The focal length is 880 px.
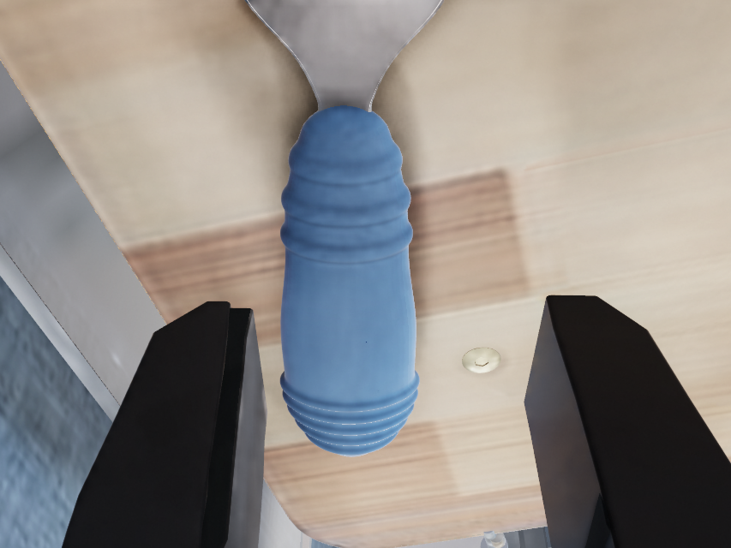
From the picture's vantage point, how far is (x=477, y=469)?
0.629 ft

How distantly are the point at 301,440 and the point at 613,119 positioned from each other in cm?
9.4

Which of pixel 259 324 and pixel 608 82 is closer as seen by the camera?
pixel 608 82

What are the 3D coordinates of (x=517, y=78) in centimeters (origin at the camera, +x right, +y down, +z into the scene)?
(2.1, -2.8, 12.4)

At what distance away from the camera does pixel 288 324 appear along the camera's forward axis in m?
0.137

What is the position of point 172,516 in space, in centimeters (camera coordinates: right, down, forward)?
(-1.9, 2.4, 8.5)

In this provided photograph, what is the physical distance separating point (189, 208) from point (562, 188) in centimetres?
5.9

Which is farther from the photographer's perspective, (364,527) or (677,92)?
(364,527)

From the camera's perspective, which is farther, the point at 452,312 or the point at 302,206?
the point at 452,312

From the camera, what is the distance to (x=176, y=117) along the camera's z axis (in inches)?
5.05

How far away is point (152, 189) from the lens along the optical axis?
0.451ft

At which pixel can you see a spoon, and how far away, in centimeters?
(346, 354), 13.7 centimeters

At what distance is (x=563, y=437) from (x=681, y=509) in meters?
0.018

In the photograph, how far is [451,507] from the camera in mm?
203

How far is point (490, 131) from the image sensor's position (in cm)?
13.0

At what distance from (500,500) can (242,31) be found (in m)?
0.127

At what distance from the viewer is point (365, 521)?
207mm

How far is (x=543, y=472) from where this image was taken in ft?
0.363
